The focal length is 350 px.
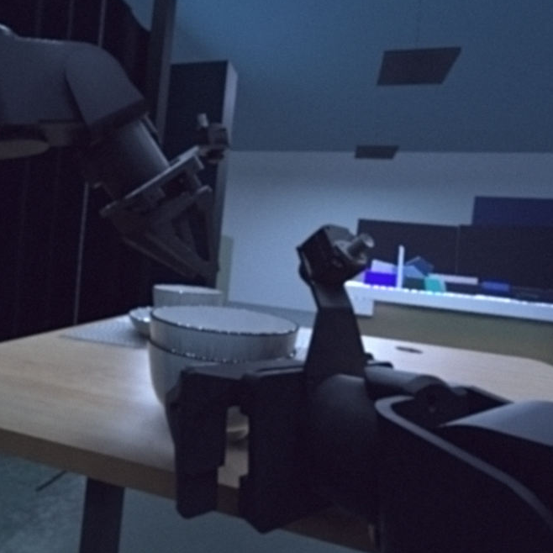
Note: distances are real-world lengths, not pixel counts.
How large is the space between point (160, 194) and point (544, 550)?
253mm

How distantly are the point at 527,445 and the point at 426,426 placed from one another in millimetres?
47

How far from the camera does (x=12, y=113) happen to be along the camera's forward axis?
206 millimetres

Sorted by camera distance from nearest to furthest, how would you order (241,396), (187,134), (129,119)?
1. (241,396)
2. (129,119)
3. (187,134)

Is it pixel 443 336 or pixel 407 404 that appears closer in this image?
pixel 407 404

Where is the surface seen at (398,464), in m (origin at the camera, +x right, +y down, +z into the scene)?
(0.037, 0.059, 0.120)

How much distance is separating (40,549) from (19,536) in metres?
0.08

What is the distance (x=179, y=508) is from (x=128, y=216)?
0.21 metres

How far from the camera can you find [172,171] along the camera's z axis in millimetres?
260

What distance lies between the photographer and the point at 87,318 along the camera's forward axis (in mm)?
1668

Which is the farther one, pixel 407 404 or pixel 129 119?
pixel 129 119

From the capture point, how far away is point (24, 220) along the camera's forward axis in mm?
1289

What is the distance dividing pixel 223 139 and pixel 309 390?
260mm

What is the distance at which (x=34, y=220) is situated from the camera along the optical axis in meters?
1.32

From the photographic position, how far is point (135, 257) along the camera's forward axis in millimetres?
1655

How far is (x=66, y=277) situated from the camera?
1480 millimetres

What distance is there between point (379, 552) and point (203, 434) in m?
0.12

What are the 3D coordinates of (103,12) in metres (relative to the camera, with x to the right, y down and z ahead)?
(-0.823, -1.253, 1.517)

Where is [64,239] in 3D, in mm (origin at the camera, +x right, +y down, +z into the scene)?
(-950, -166, 1459)

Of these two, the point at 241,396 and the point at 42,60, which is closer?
the point at 241,396

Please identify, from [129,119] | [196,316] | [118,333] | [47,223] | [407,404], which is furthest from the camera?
[47,223]

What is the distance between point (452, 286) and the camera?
2.06 metres

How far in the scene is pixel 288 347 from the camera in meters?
0.25
